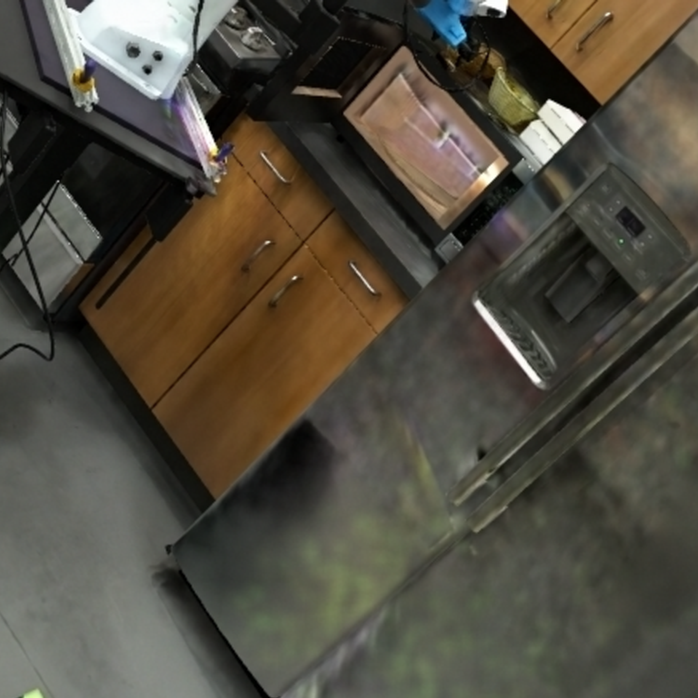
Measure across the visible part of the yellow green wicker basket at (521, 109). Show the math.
Actual size ≈ 13.3 cm
Edges: (492, 83), (531, 122)
Size in pixels = √((531 - 492)² + (122 - 83)²) = 55 px
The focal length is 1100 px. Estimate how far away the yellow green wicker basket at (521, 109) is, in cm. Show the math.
Depth = focal length × actual size / size in pixels = 1100 × 13.3 / 55 = 266.0 cm
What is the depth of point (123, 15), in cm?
184.5
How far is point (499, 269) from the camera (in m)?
2.074
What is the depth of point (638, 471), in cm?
196.4
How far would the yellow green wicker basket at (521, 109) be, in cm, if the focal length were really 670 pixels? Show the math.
Depth = focal length × actual size / size in pixels = 670 × 13.3 / 55 = 162.0 cm
